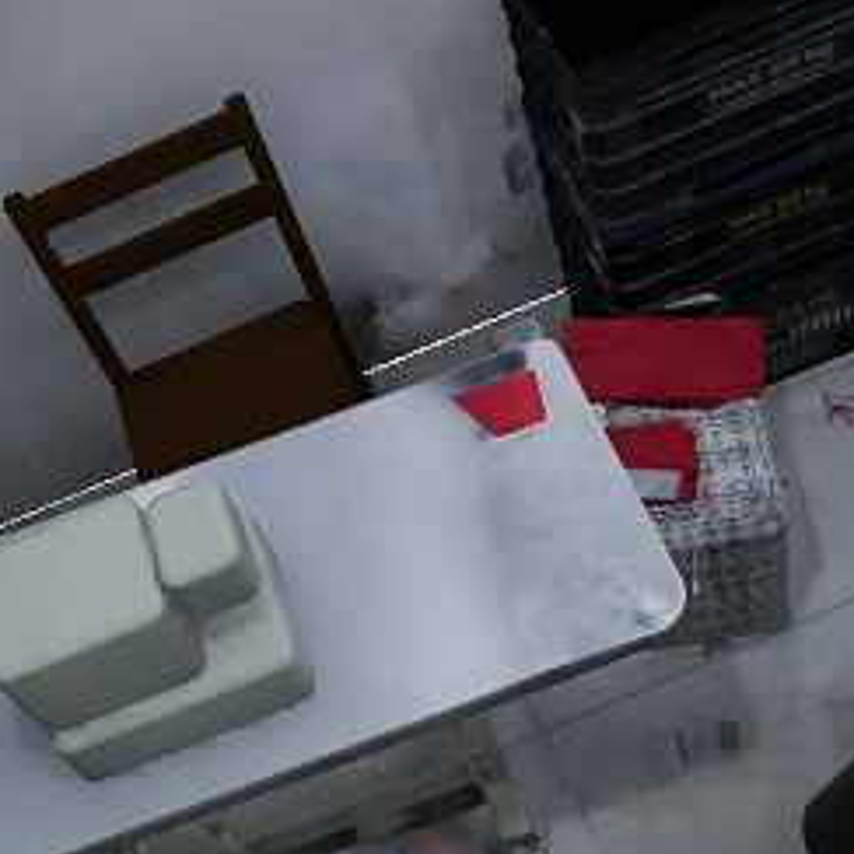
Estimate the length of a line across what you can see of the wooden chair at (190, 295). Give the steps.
True size ≈ 41.0 cm
Endpoints: (87, 342), (307, 244)
Size in pixels = √((307 - 87)² + (342 - 244)²) = 241 px
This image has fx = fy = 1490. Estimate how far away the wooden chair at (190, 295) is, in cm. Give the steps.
Distance = focal length · true size / size in pixels = 1490 · 41.0 / 241 = 253.5 cm
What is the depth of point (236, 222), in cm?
243.8
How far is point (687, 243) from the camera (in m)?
2.367
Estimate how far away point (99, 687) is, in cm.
171.5
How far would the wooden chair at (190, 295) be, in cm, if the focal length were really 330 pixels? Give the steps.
Distance = focal length · true size / size in pixels = 330 · 41.0 / 241 = 56.1 cm
